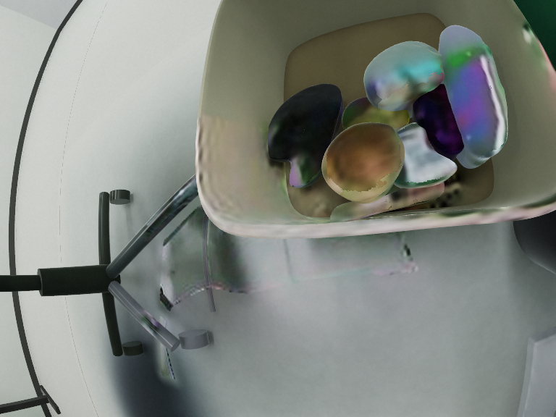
**Looking at this photo, what's the depth of the elongated iridescent slab at column 465, row 52 in m? Roughly is fine. Tell me briefly.**
0.13 m.

**How far away does the dark metal stand at column 88, row 283 sit from the point where this was shot in m? Roughly is fine. Tell me briefly.**
Somewhere near 0.38 m.

**What depth would a depth sensor at the camera report for the spot at pixel column 550, row 173 in m? Roughly is fine. Tell me briefly.**
Roughly 0.09 m from the viewpoint.

**For this photo, is the spot at pixel column 318, row 24 or the spot at pixel column 510, row 135 closer to the camera? Answer in a sentence.**
The spot at pixel column 510, row 135 is closest.

**How far does the spot at pixel column 354, row 160 lie from the point of view of this shot in m? Roughly is fine. Answer in a sentence.**
The spot at pixel column 354, row 160 sits about 0.17 m away.

**please estimate depth for the spot at pixel column 295, row 3
Measure in m. Roughly is fine. Tell me briefly.**
0.22 m, roughly.

**Find the distance between the spot at pixel column 413, row 190 and the camera. Measure in m. Roughly is fine. Tell me briefly.**
About 0.19 m from the camera.

**Now find how far the dark metal stand at column 88, row 283 is from the spot at pixel column 318, row 24. Measure in m. Roughly is fine. Answer in a sentence.**
That's roughly 0.55 m.

